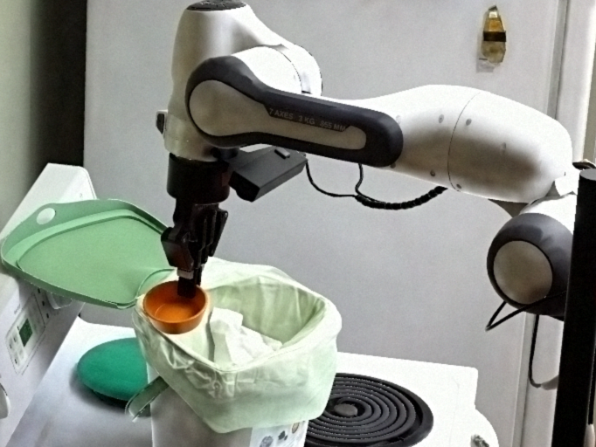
The depth of the large coil stove burner @ (331, 422) is 313 cm.
The vector from the surface at (204, 302) to the small orange dish @ (163, 313) has a length of 5 cm.
Looking through the camera, the surface at (342, 432) is about 310 cm away.
Measured from the camera, the small orange dish @ (163, 313) is 276 cm away.
A straight line from the large coil stove burner @ (331, 422) to the surface at (342, 432) would be 3 cm long.
The segment joining the surface at (121, 288) and the surface at (327, 445) has a length of 36 cm.
Of the surface at (52, 292) and the surface at (369, 100), the more remote from the camera is the surface at (52, 292).
Seen from the camera, the surface at (204, 302) lies at a depth of 274 cm.
